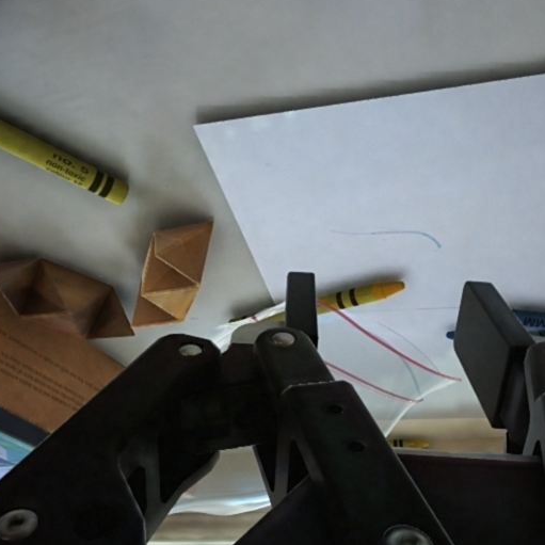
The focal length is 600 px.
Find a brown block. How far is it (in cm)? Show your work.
Position in the image: (94, 301)
Opposite edges: (53, 329), (73, 270)
Size in pixels = sqrt((73 - 53)^2 + (329 - 270)^2) = 62 px
True size: about 2.9 cm
Distance = focal length * true size / size in pixels = 600 * 2.9 / 62 = 28.1 cm
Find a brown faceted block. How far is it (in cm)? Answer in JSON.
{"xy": [171, 284], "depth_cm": 24.0}
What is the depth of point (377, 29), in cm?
16.1
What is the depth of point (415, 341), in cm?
31.1
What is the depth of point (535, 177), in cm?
20.4
